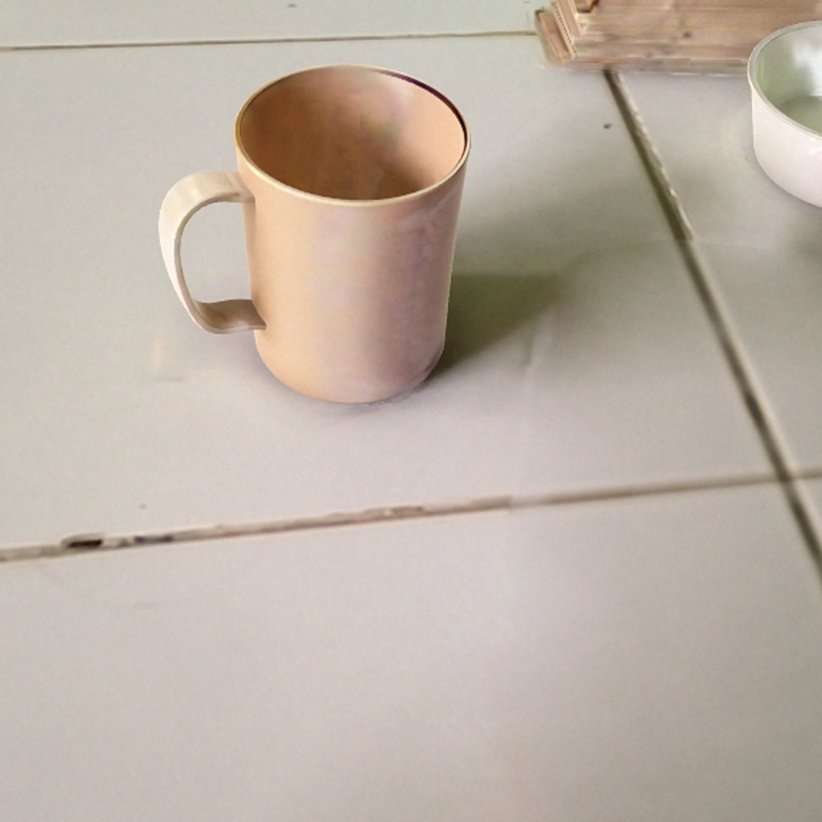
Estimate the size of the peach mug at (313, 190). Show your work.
Physical size ≈ 12.1 cm
Opposite edges: (287, 385), (330, 64)
Apparent size = sqrt((330 - 287)^2 + (385 - 64)^2) = 324 px
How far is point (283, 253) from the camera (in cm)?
51.3
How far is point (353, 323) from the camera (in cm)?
53.1
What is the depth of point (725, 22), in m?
0.729
